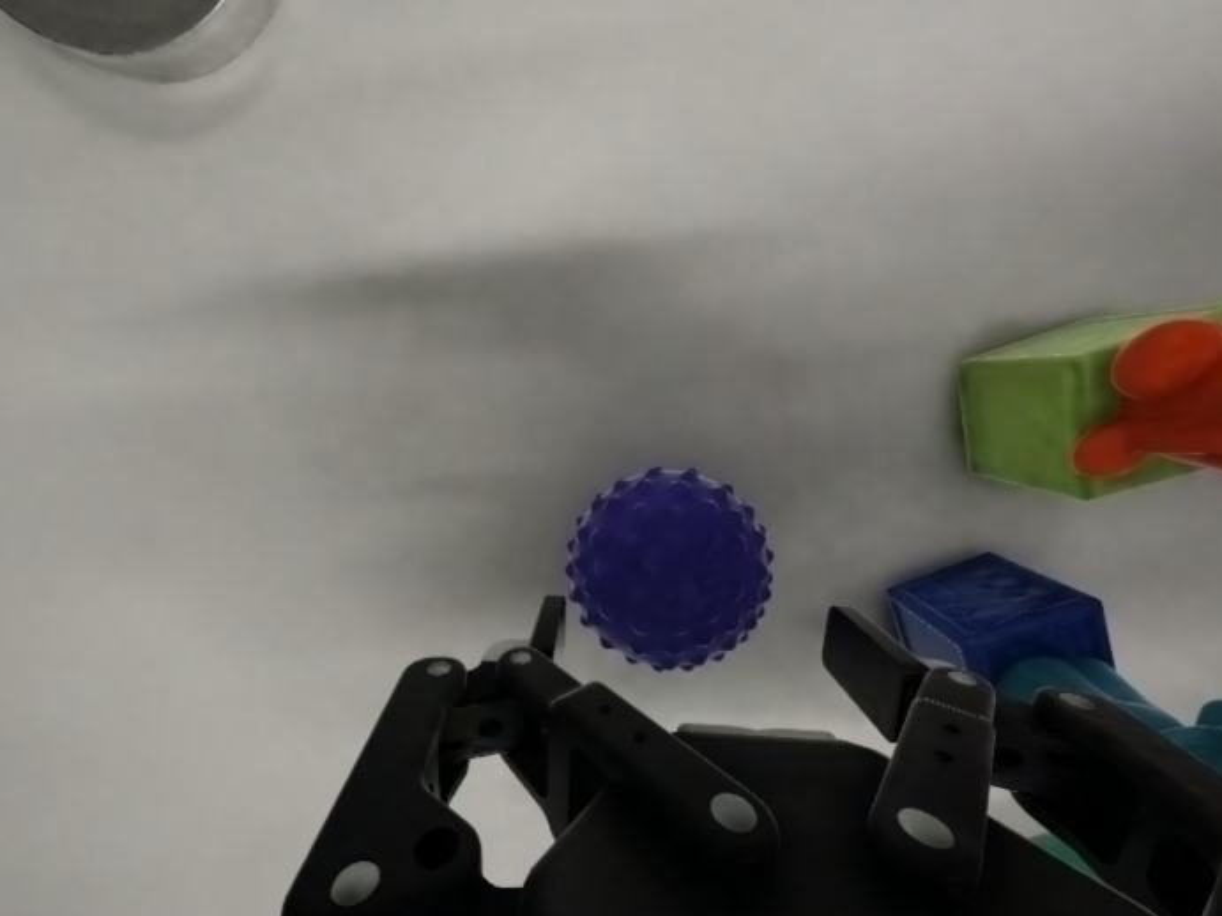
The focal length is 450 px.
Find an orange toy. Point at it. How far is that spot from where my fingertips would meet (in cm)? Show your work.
Where the fingertips would meet: pixel (686, 609), depth ≈ 16.4 cm
Orange toy: pixel (1194, 421), depth ≈ 13.8 cm
Forward = object depth − fingertip depth = 13.8 − 16.4 = -2.6 cm
Right of the fingertips ≈ 14.9 cm
Down from the fingertips ≈ -6.2 cm
Total distance = √(forward² + right² + down²) = √((-2.6)² + 14.9² + (-6.2)²) = 16.3 cm
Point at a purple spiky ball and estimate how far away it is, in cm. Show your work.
Location: (651, 573)
Edge pixels: (575, 603), (765, 536)
Apparent size = √((765 − 575)² + (603 − 536)²) = 201 px
Real size ≈ 7.7 cm
Depth = focal length × real size ÷ apparent size = 450 × 7.7 ÷ 201 = 17.2 cm
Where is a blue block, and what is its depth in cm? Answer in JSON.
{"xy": [1049, 616], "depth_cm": 18.3}
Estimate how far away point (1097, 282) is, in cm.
19.5
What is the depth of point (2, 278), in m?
0.221
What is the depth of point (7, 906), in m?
0.354
